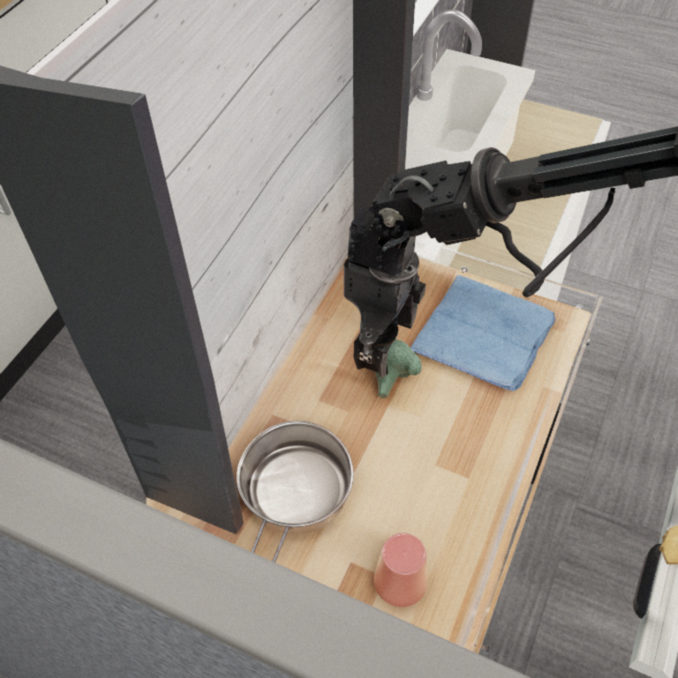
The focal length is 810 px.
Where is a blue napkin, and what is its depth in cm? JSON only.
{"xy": [455, 339], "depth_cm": 76.6}
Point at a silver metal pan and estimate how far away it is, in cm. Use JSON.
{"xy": [297, 483], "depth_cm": 68.3}
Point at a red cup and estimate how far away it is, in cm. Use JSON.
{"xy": [401, 557], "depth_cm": 58.8}
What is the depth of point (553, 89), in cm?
200.3
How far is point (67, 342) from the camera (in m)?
1.542
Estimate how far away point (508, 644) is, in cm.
118.5
